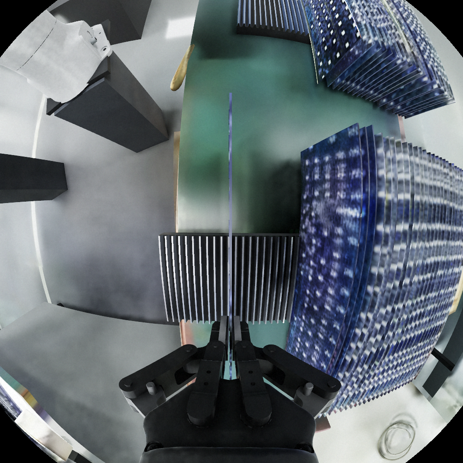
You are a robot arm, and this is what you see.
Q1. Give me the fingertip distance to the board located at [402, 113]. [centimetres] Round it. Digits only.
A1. 43

